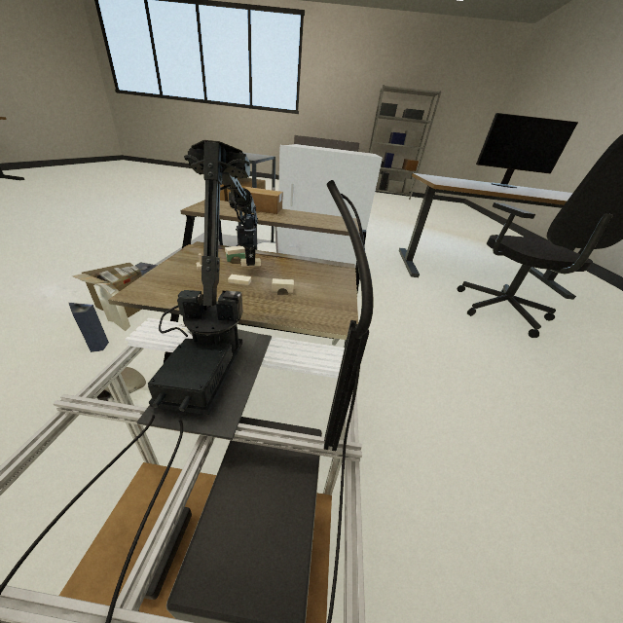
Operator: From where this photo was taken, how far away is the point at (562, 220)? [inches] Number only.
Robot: 52.7
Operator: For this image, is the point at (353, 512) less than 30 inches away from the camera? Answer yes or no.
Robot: yes
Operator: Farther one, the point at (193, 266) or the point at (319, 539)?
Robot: point at (193, 266)
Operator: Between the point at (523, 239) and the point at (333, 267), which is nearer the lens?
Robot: point at (333, 267)
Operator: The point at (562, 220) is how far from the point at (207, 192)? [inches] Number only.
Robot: 67.4
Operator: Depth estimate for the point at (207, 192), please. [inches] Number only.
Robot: 17.9
